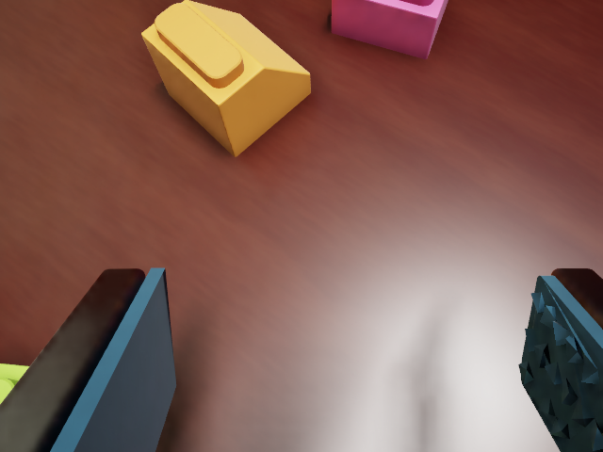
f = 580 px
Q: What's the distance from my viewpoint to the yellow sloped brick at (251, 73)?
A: 149 mm.
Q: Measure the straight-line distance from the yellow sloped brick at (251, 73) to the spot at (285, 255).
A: 49 mm.
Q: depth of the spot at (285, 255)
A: 162 mm.
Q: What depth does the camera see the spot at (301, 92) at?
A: 174 mm.
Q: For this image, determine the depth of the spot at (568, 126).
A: 172 mm.
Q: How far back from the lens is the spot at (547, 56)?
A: 180 mm.
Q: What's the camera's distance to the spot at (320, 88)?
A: 180 mm.
